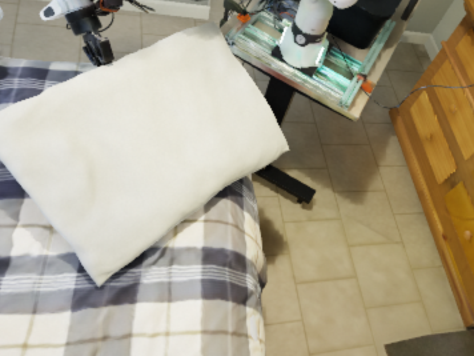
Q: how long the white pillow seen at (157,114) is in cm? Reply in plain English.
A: From one end to the other, the white pillow seen at (157,114) is roughly 69.4cm.
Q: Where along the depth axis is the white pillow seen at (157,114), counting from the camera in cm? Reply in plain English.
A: The camera sees the white pillow seen at (157,114) at a depth of 119.7cm.
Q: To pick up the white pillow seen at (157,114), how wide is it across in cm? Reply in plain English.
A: The white pillow seen at (157,114) is approximately 45.3cm in width.
